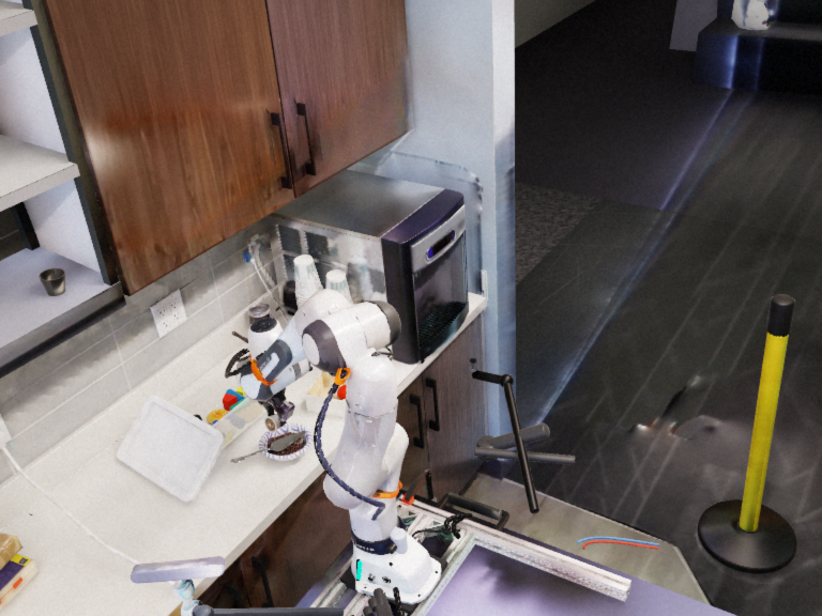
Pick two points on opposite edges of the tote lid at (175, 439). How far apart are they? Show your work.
Real size ~ 21.0 cm
Opposite edges: (152, 482), (190, 414)
Size in the image = sqrt((190 - 152)**2 + (482 - 414)**2) = 78 px
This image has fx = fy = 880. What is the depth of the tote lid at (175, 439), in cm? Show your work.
Distance = focal length * real size / size in the image = 880 * 21.0 / 78 = 236.9 cm
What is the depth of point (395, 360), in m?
2.809
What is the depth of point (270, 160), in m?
2.353
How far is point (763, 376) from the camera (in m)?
2.800
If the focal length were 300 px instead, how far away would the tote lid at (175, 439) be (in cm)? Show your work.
Distance = focal length * real size / size in the image = 300 * 21.0 / 78 = 80.8 cm
